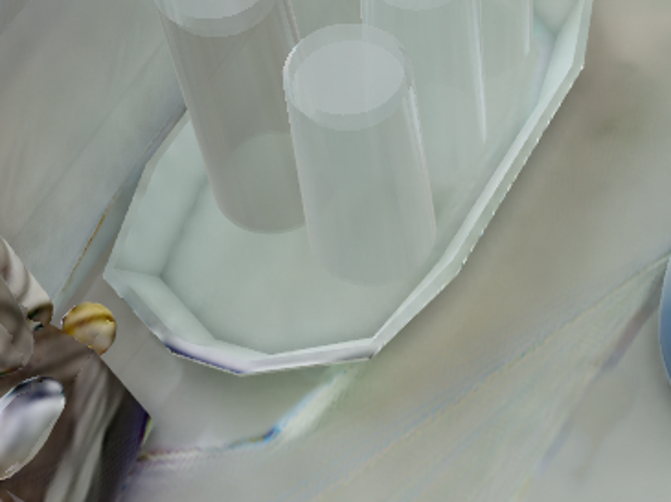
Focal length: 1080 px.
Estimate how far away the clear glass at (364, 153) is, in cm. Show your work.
Real span ≈ 5.6 cm
Opposite edges: (296, 164), (424, 145)
Span in the image = √((424 - 296)² + (164 - 145)²) = 129 px
Depth = focal length × real span / span in the image = 1080 × 5.6 / 129 = 46.9 cm
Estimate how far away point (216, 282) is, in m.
0.531
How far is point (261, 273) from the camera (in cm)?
53.3
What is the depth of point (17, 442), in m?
0.360
